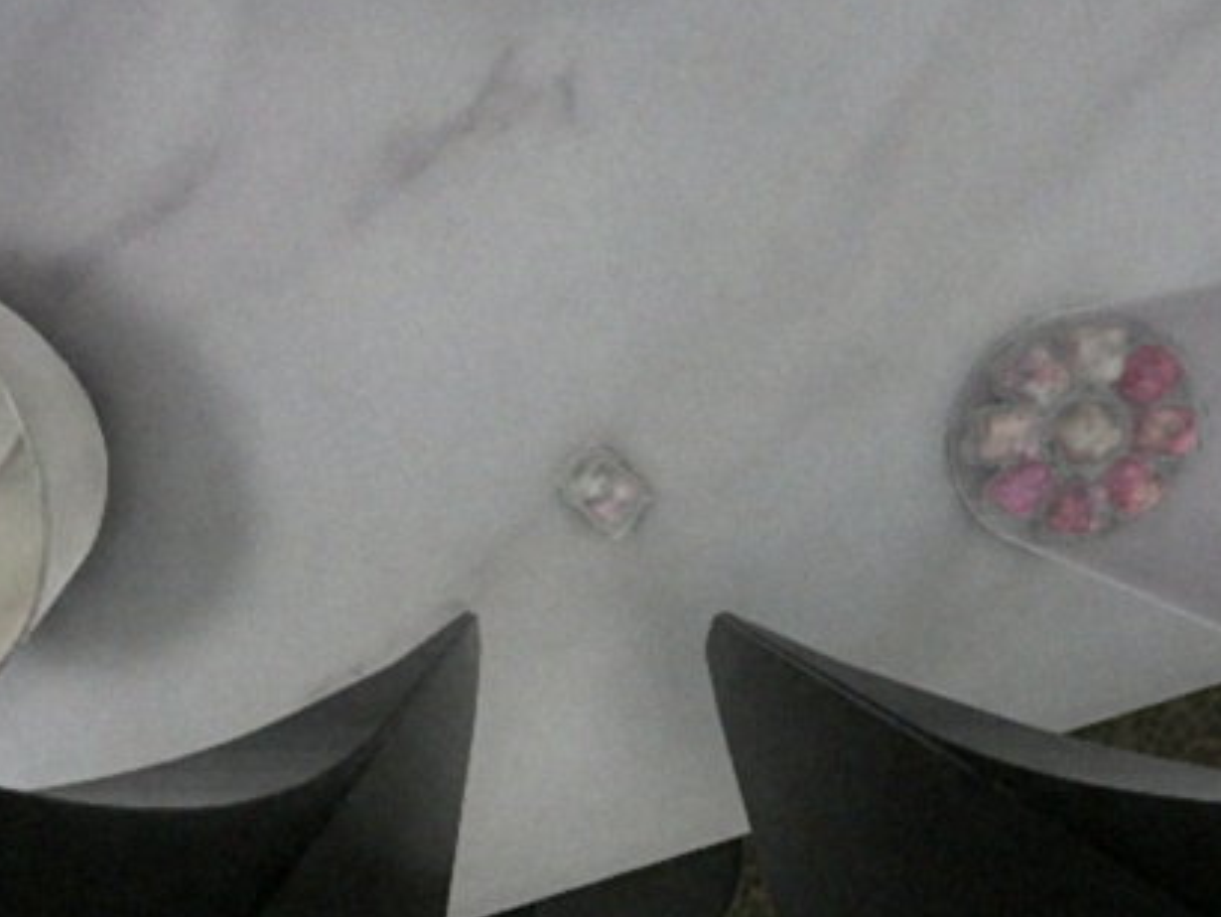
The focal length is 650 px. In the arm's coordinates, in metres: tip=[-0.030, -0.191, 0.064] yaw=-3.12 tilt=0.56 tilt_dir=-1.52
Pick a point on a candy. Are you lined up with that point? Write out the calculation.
Candy: pixel (603, 471)
Spot straight below the gripper: (580, 542)
Offset right in the image ≈ 0.005 m
Offset up in the image ≈ 0.022 m
Image right, in the arm's axes = (cos(yaw), sin(yaw)) = (cos(-3.12), sin(-3.12)) = (-1.000, -0.022)
Image up, in the arm's axes = (-sin(yaw), cos(yaw)) = (0.022, -1.000)
Move = offset right * image right + offset up * image up = 0.005 * (-1.000, -0.022) + 0.022 * (0.022, -1.000) = (-0.005, -0.022) m
New position = tip + move = (-0.030, -0.191) + (-0.005, -0.022) = (-0.035, -0.213) m
Length of the move = sqrt((-0.005)^2 + (-0.022)^2) = 0.023 m
Lined up (within 0.02 m)? 0.023 >= 0.02, so no
